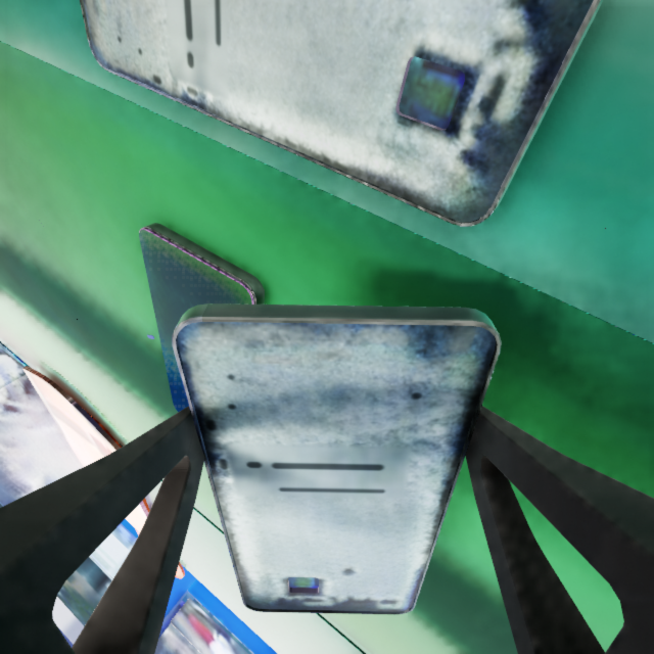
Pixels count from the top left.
> what is distance of the surface at (562,38) to the camera
7.9 centimetres
> Guess how far the surface at (535,387) is from the lens.
13.3 centimetres
> Say the depth of the surface at (84,391).
47.7 centimetres
> between the surface at (298,251) and the surface at (287,340) which is further from camera
the surface at (298,251)
> Tell me: the surface at (501,309) or the surface at (632,206), which is nearer the camera?
the surface at (632,206)
> What distance separates the surface at (535,387) from the surface at (287,340)?
9.1 centimetres
> Distance, the surface at (632,206) to the surface at (84,391)?
54.1 centimetres
